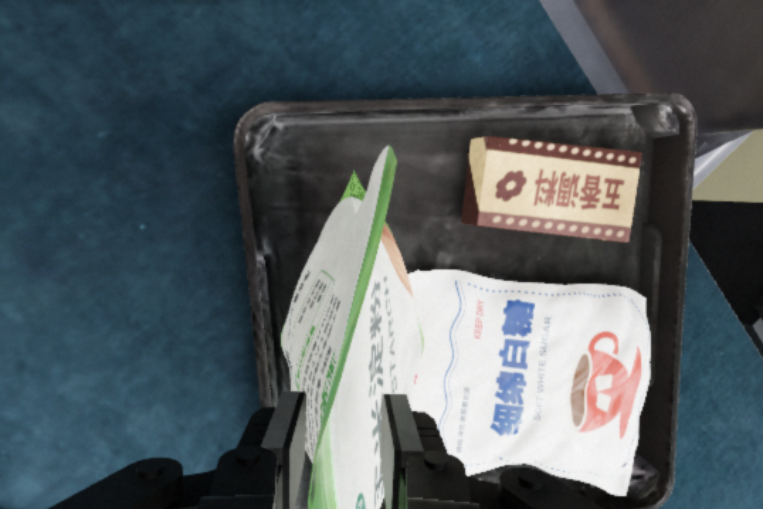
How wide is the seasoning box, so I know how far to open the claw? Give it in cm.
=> 5.4
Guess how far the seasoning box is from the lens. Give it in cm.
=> 32.1
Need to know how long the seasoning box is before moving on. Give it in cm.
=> 11.0
